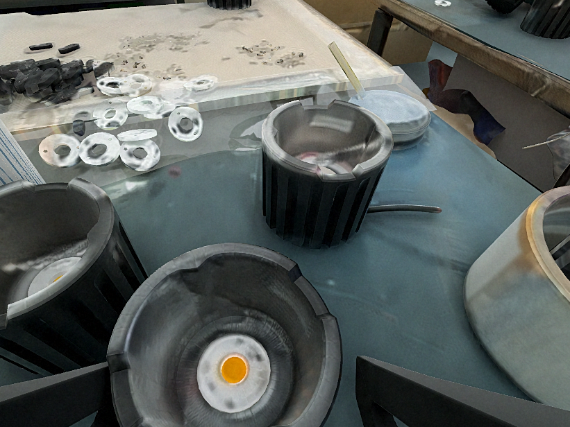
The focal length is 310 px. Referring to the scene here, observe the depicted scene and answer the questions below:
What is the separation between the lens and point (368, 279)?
0.160 m

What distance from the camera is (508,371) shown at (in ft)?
0.430

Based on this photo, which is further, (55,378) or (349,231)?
(349,231)

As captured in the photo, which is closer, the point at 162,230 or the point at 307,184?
the point at 307,184

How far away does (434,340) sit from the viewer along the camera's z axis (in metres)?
0.142

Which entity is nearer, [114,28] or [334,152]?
[334,152]

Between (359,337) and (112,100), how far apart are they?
0.224 meters

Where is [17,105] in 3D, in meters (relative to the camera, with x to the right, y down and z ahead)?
(-0.210, -0.084, 0.227)

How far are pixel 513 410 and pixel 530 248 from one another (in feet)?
0.288

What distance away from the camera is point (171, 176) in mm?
200

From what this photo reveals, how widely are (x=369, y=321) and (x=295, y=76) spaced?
213 millimetres

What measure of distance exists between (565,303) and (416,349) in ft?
0.183

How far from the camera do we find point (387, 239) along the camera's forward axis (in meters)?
0.177

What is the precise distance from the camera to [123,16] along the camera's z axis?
358 millimetres

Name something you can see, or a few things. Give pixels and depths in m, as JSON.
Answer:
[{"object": "black finned heatsink", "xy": [255, 387], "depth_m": 0.102}, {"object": "white washer", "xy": [147, 146], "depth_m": 0.200}]

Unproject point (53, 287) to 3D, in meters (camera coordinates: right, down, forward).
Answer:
(-0.068, 0.022, 0.086)

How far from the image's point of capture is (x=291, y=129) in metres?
0.168

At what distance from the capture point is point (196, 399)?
10.0cm
